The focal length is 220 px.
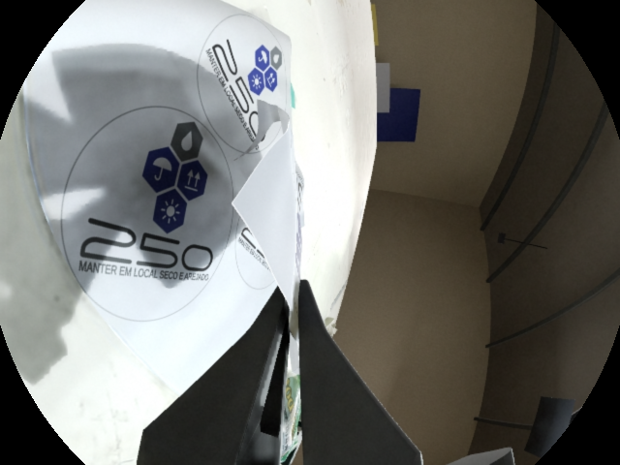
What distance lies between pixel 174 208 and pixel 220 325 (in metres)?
0.106

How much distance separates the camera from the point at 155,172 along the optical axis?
93 mm

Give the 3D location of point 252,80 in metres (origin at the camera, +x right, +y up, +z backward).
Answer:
(-0.046, 0.121, -0.145)

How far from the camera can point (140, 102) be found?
0.072m

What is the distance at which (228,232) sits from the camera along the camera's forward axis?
0.160 metres

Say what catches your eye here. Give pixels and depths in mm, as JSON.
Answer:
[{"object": "white printed paper sheet", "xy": [265, 198], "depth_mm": 37}]

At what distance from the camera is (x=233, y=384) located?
0.037 m

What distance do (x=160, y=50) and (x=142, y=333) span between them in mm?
153

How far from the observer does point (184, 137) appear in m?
0.105

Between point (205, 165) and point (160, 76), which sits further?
point (205, 165)

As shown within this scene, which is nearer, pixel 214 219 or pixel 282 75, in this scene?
pixel 214 219

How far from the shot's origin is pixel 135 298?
0.289 feet

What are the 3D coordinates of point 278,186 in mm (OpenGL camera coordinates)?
(-7, 10, -45)

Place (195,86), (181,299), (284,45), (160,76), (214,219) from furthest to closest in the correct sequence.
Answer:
1. (284,45)
2. (214,219)
3. (181,299)
4. (195,86)
5. (160,76)

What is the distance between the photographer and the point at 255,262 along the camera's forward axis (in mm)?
205

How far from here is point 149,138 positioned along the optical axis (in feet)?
0.275

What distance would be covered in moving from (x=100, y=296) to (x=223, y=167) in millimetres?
112

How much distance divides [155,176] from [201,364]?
0.466 feet
